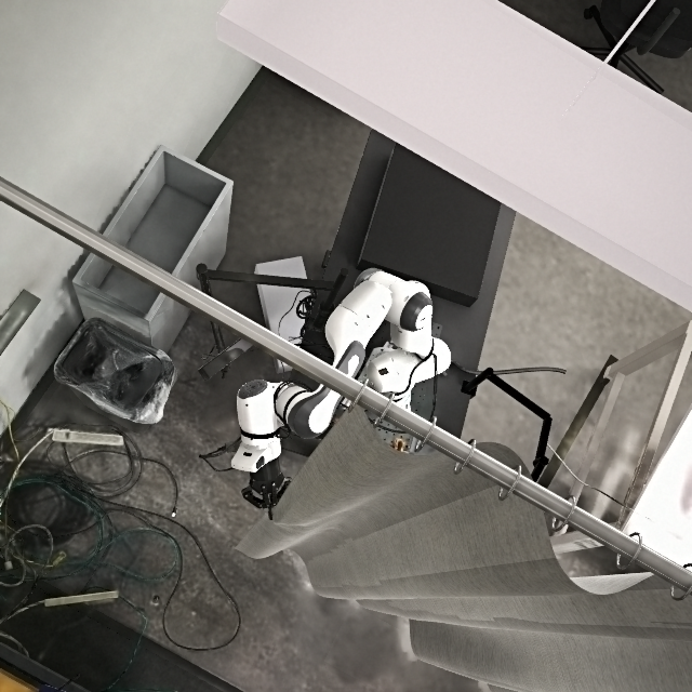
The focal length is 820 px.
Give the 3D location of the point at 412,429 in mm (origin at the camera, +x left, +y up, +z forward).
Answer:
(-81, -103, 1009)

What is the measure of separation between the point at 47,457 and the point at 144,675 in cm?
92.0

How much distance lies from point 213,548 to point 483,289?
1.48 meters

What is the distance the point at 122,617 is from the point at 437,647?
3.941ft

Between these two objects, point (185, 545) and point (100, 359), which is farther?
point (185, 545)

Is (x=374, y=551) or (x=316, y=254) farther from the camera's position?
(x=316, y=254)

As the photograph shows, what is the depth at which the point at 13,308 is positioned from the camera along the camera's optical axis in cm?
253.2

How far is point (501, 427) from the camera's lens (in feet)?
12.02

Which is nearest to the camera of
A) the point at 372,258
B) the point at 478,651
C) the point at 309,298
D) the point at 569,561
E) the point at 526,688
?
the point at 526,688

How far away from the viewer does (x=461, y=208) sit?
288.1 cm

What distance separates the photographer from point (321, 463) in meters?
1.36

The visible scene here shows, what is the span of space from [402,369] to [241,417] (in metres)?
0.60

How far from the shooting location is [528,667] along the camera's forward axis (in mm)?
2148

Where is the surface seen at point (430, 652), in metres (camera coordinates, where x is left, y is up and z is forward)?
(-0.309, -1.117, 3.004)

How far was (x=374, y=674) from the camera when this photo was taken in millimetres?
3261

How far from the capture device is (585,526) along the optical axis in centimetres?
101.1

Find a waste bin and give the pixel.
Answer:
(141, 393)

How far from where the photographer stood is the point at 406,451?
2.68 meters
